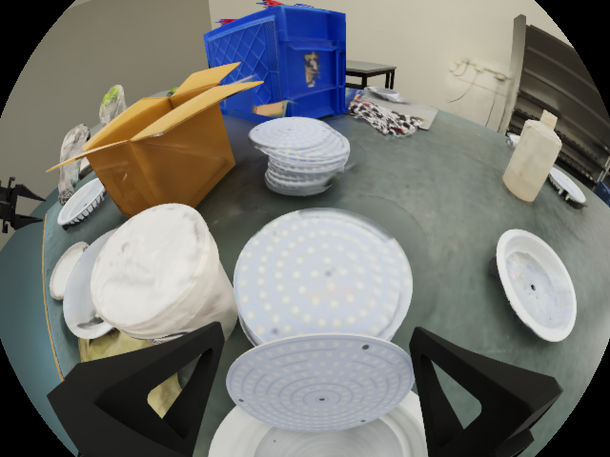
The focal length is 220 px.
How much farther into the scene does the led discs at <310, 156> lie than the white round led board at <288, 376>? 15.3 cm
In three-dimensional space, how far apart are the white round led board at <288, 376> and the led disc at <368, 276>? 7.2 cm
More than 60 cm between the camera and the open cardboard box at <173, 149>? no
Say the depth of the white housing at <538, 280>. 17.6 cm
Which is the more distant of pixel <140, 284> and pixel <385, 231>? pixel <385, 231>
I'd like to know how much farther the led disc at <368, 276> is than pixel <274, 384> from where the camera is. 2.9 cm
Measure how far the white housing at <538, 280> and the open cardboard box at <173, 149> are from each other. 51.9 cm
